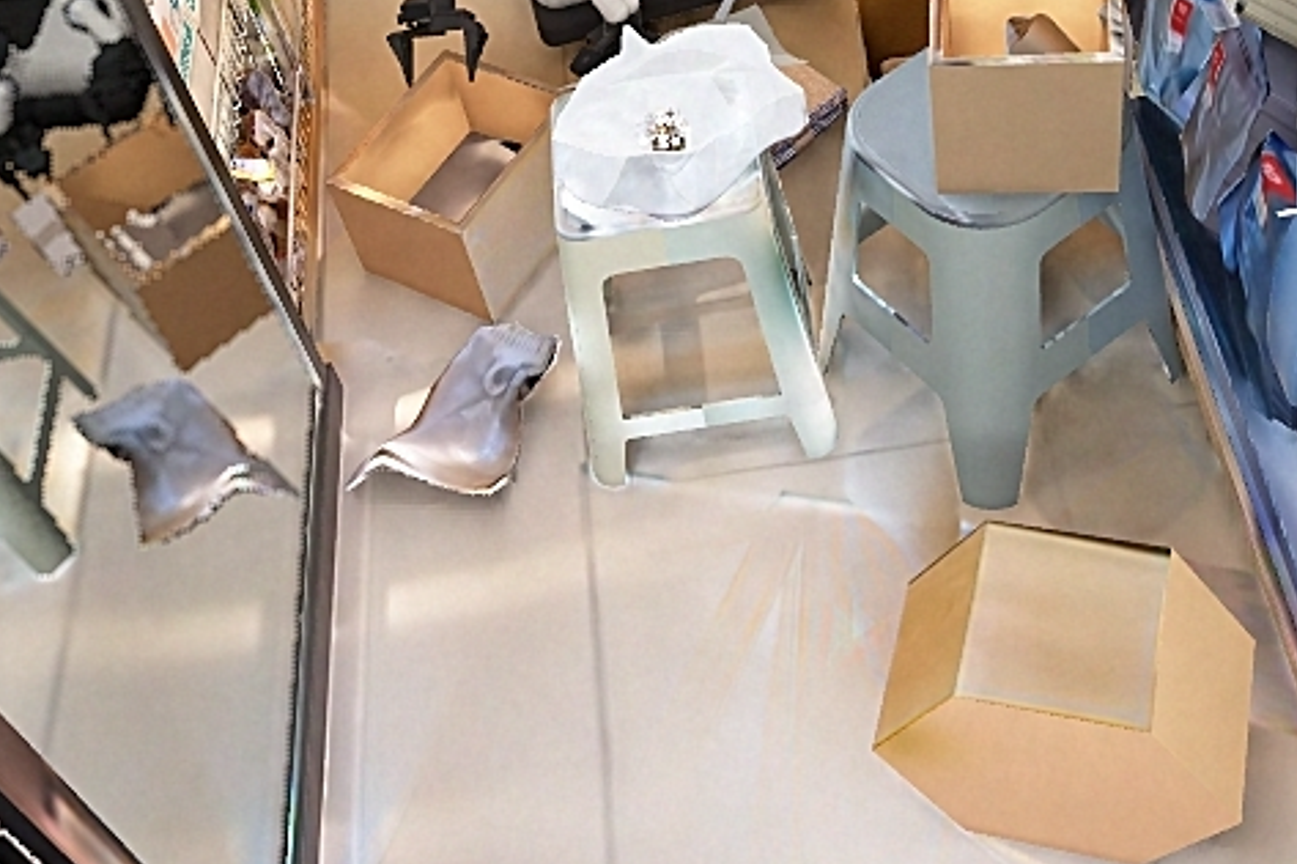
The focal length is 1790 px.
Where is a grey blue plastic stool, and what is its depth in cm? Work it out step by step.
Position in the image: (887, 174)
Opposite edges: (828, 263), (1170, 304)
Span in pixels = √((1170 − 828)² + (304 − 263)²) = 344 px
Real span ≈ 42.9 cm
Depth = focal length × real span ÷ span in pixels = 1790 × 42.9 ÷ 344 = 223.2 cm
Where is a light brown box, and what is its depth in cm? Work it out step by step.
Position in the image: (1004, 654)
Opposite edges: (891, 654), (1246, 725)
Span in pixels = √((1246 − 891)² + (725 − 654)²) = 362 px
Real span ≈ 37.1 cm
Depth = focal length × real span ÷ span in pixels = 1790 × 37.1 ÷ 362 = 183.5 cm
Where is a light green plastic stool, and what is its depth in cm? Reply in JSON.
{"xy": [769, 245], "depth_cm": 212.2}
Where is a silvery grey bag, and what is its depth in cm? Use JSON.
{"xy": [503, 366], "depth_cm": 251.6}
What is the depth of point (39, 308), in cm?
162.8
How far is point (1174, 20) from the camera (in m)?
2.252
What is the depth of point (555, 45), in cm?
291.3
